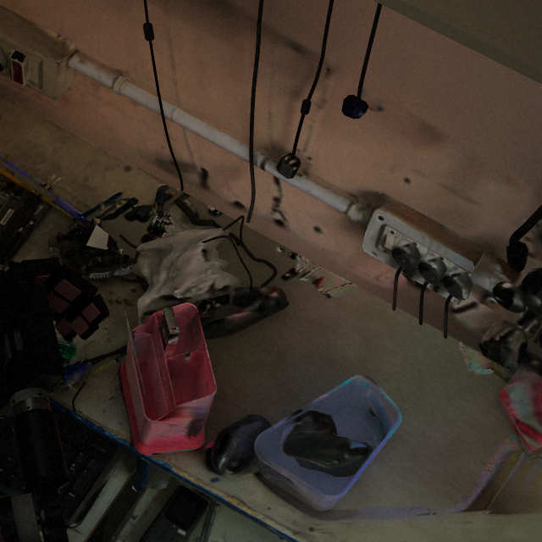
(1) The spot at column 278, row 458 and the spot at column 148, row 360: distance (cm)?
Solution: 23 centimetres
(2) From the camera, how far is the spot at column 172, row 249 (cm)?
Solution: 195 centimetres
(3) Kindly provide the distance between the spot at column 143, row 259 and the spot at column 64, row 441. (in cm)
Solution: 29 centimetres
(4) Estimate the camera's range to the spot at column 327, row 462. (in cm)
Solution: 176 centimetres
